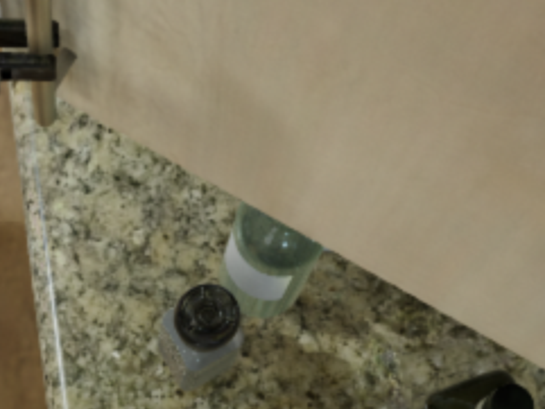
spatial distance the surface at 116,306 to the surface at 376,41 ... 0.9 m
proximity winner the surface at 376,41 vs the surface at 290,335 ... The surface at 376,41
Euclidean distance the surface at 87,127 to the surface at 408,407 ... 0.4 m
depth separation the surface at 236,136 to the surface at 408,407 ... 0.7 m
